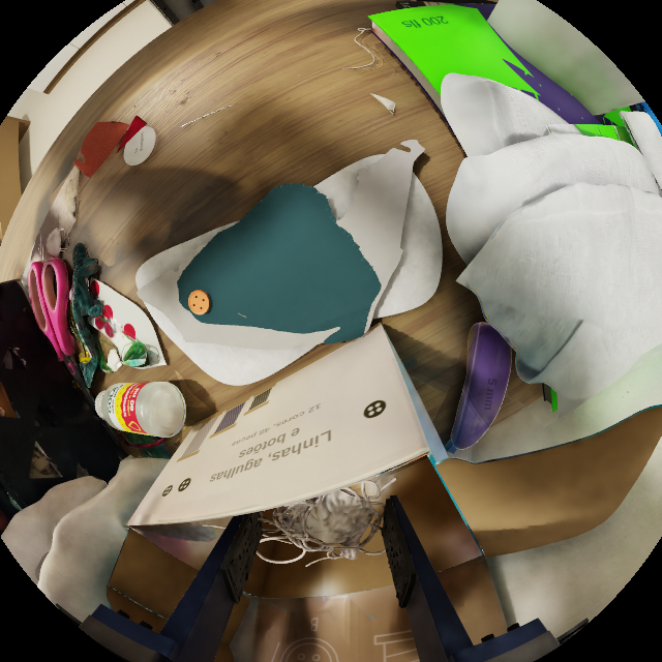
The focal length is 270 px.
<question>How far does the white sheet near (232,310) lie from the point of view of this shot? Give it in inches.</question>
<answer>Around 5.4 inches</answer>
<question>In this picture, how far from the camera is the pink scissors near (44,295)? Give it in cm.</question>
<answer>Around 13.6 centimeters</answer>
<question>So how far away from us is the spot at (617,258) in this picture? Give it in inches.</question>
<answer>Around 2.7 inches</answer>
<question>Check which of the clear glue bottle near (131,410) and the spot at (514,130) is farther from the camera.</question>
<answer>The clear glue bottle near (131,410)</answer>
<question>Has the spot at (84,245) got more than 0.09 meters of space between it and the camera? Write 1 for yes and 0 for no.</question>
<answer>1</answer>
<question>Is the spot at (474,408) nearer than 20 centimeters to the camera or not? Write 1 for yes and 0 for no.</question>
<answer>1</answer>
